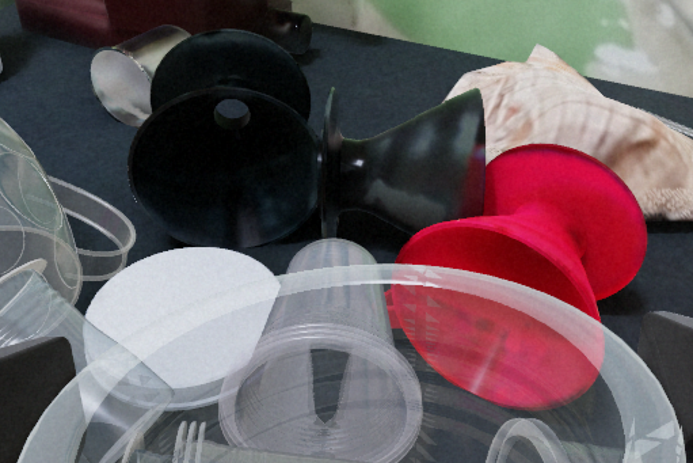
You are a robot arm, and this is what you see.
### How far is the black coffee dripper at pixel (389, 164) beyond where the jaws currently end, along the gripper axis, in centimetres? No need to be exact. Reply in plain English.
Counting only the direction the gripper points, the black coffee dripper at pixel (389, 164) is ahead of the jaw tips by 24 cm.

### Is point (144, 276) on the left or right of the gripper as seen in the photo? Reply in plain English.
The lateral correction needed for point (144, 276) is to the left.

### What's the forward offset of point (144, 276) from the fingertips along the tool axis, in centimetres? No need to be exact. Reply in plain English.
Along where the gripper points, the separation between its tips and point (144, 276) is 22 cm.

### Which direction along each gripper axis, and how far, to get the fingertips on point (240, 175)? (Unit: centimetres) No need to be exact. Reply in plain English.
The TCP reaches point (240, 175) after a tool-frame translation of 8 cm left, 7 cm down and 29 cm forward.

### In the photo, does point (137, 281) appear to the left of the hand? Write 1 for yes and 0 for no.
1

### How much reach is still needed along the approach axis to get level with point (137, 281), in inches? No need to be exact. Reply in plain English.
The gripper's remaining advance to be level with point (137, 281) is 8 in.

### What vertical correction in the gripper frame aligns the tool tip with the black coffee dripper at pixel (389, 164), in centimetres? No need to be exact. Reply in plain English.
In the gripper frame, the vertical correction needed to align with the black coffee dripper at pixel (389, 164) is 5 cm down.

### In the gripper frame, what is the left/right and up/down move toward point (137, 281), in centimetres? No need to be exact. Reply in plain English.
The alignment correction needed for point (137, 281) in the tool frame is 11 cm left and 10 cm down.

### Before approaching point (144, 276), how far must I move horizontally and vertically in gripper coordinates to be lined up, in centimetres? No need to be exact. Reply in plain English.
To line the gripper up with point (144, 276) in its own frame, it should move 11 cm left and 10 cm down.

